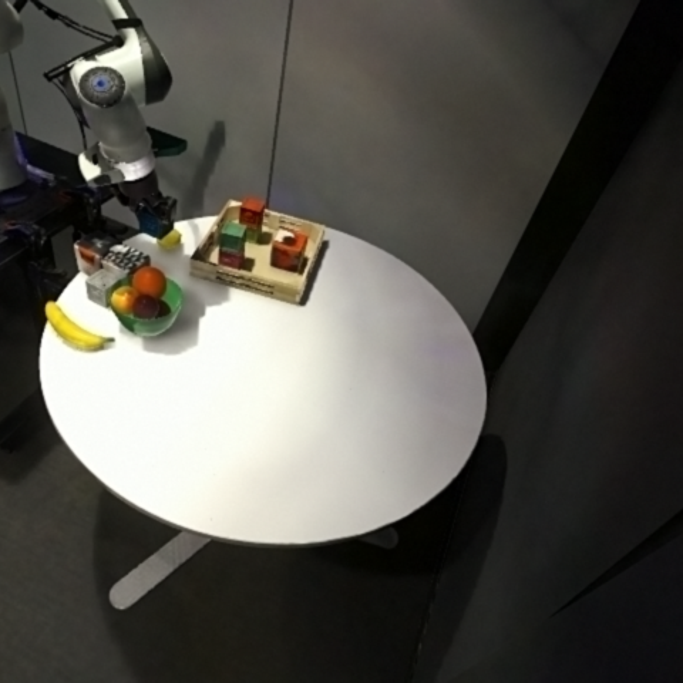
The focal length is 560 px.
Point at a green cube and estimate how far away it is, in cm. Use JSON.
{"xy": [235, 245], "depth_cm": 137.5}
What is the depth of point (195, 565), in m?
1.614
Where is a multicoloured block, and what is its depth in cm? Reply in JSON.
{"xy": [293, 249], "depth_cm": 140.4}
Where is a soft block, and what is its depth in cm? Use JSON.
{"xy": [124, 259], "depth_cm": 126.3}
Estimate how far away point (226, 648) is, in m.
1.477
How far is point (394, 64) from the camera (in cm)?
178.0
